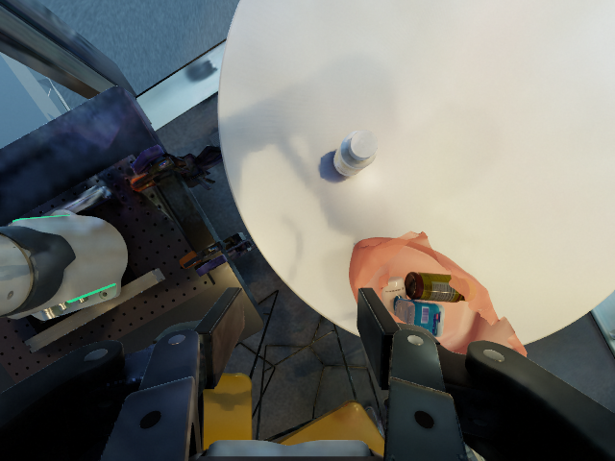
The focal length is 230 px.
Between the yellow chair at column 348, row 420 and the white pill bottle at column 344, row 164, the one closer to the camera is the white pill bottle.
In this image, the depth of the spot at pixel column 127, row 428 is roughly 38 mm.
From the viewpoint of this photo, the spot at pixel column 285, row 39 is 391 mm away.
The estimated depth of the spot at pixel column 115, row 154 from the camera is 453 mm.
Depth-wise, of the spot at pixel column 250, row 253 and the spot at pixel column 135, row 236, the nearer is the spot at pixel column 135, row 236.
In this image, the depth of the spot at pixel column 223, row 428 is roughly 790 mm.
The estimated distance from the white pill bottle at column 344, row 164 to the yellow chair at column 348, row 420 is 890 mm.
